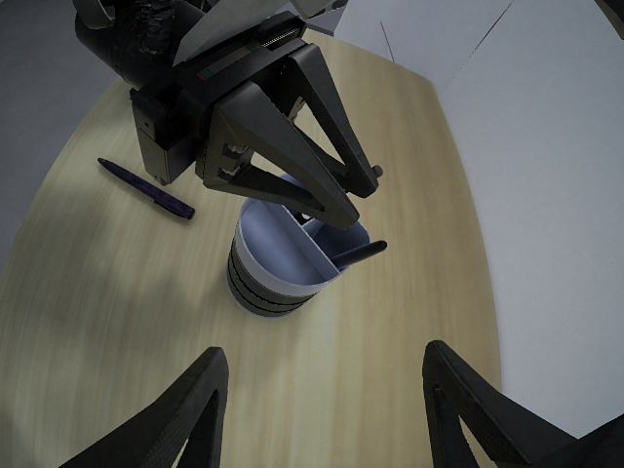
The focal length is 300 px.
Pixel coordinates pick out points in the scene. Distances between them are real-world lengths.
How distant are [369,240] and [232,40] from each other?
0.156 m

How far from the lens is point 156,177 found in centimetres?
13.6

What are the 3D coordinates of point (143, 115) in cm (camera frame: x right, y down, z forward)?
(-6.1, -4.3, 9.0)

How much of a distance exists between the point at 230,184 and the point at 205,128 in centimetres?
4.2

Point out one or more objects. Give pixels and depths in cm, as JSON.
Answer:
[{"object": "dark blue pen", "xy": [189, 214], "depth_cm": 26.6}, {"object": "black pen", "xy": [357, 253], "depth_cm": 16.5}]

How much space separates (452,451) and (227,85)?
0.150 m

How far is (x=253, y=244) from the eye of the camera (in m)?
0.200

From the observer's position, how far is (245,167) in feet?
0.491

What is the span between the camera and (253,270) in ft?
0.600

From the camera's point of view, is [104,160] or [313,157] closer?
[313,157]

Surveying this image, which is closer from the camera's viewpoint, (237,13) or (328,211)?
(237,13)

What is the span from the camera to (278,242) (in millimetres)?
207

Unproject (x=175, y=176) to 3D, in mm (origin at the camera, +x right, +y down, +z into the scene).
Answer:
(-64, -27, 129)

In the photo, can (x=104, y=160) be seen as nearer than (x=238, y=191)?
No

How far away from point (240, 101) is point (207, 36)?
0.092 ft

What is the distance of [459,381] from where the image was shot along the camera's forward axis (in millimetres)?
69

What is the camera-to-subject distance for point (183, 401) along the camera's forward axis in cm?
6.3

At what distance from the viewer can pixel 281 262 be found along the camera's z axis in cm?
20.0
